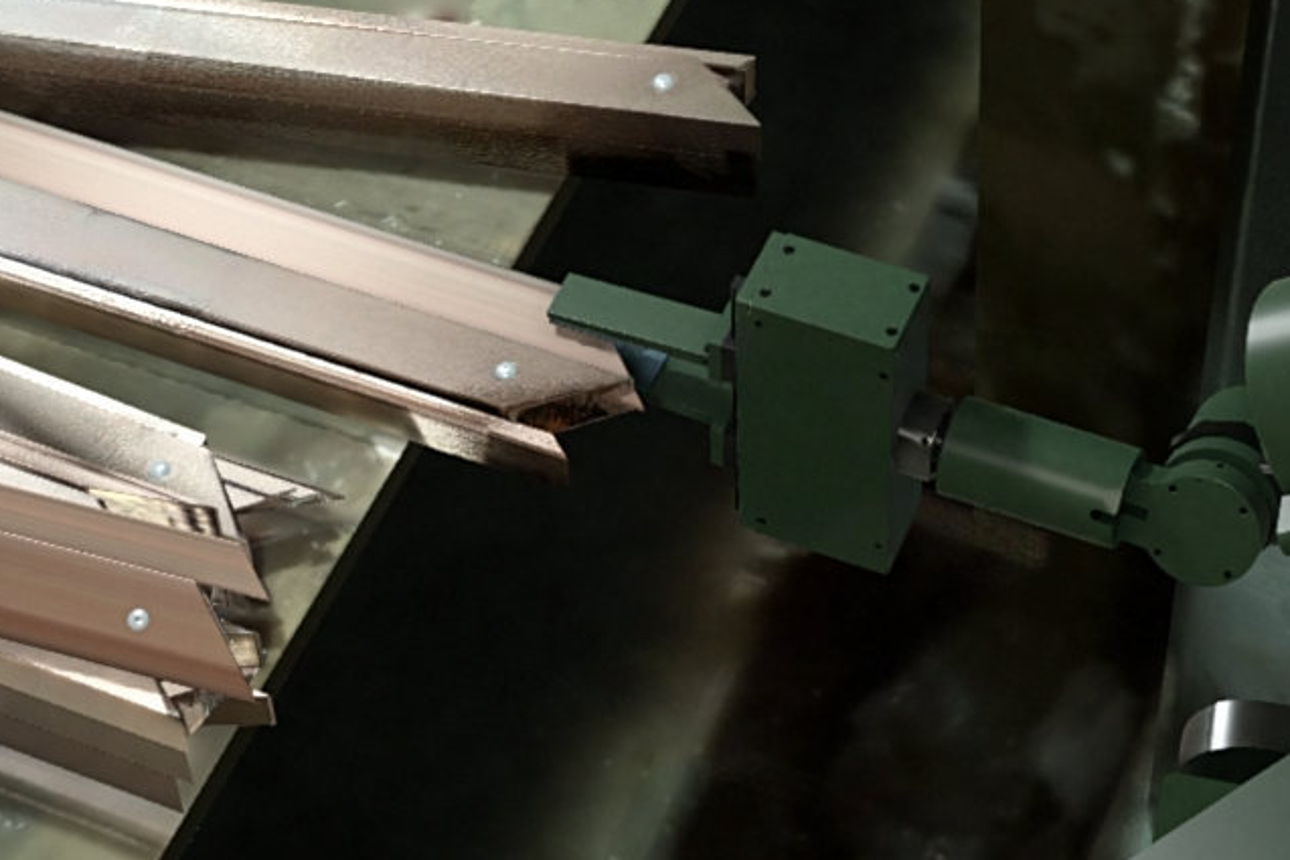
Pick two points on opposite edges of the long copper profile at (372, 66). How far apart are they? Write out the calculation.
Real span ≈ 6.2 cm
Edge pixels: (363, 149), (379, 14)
Span in pixels = √((379 − 363)² + (149 − 14)²) = 136 px
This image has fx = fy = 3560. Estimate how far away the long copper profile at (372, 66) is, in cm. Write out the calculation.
Distance = focal length × real span ÷ span in pixels = 3560 × 6.2 ÷ 136 = 162.3 cm
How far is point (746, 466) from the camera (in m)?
1.545
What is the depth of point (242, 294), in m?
1.551
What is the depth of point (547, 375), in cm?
152.1
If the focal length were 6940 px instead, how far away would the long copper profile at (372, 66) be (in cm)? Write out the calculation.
Distance = focal length × real span ÷ span in pixels = 6940 × 6.2 ÷ 136 = 316.4 cm
